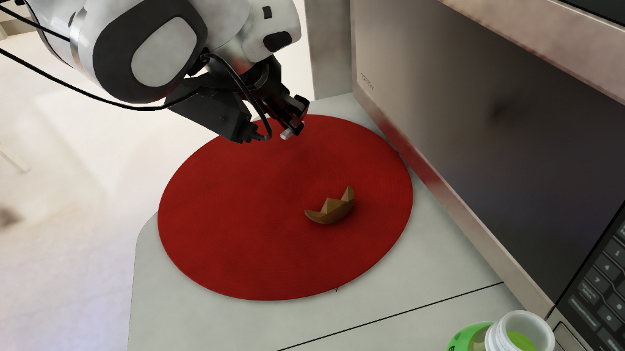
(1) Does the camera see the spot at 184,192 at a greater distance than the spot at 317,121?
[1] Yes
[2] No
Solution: [2]
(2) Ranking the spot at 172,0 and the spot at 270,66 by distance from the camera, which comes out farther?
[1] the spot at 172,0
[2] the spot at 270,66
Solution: [2]
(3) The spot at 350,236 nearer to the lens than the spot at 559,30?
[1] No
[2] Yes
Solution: [1]
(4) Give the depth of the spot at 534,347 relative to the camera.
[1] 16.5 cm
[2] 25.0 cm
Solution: [2]
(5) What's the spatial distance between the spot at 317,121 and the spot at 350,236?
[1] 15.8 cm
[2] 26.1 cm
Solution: [2]
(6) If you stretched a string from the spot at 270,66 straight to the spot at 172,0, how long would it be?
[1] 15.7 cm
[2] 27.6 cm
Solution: [1]
